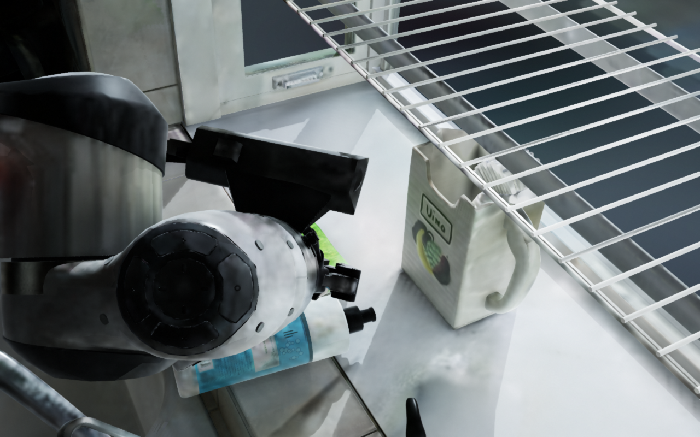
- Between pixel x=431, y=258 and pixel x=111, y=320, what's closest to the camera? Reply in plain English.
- Pixel x=111, y=320 is closer to the camera.
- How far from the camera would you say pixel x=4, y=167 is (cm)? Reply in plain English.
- About 43.2 centimetres from the camera.
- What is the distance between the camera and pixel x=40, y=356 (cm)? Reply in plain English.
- Around 42.8 centimetres.
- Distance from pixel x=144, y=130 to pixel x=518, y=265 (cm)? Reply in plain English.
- Somewhere around 41.4 centimetres.
